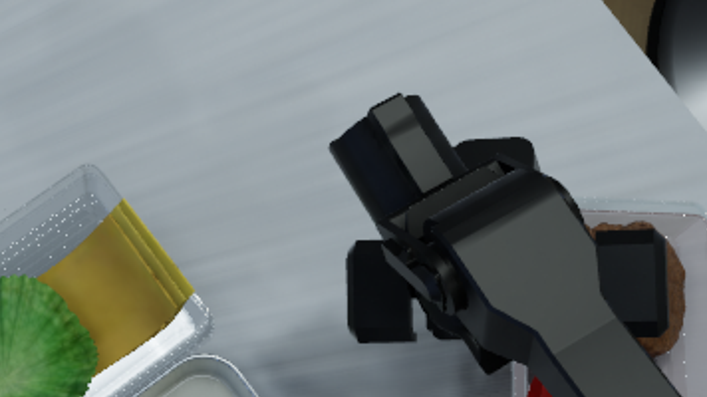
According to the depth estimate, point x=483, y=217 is 27.0 inches from the camera.
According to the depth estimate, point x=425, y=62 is 42.3 inches from the camera.
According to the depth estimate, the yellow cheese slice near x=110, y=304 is 37.8 inches from the camera.
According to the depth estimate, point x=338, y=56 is 42.0 inches from the camera.
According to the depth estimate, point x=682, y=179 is 42.4 inches from the camera.
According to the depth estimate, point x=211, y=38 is 41.7 inches from the camera.
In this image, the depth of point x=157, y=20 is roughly 41.6 inches.
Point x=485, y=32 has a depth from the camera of 42.8 inches.
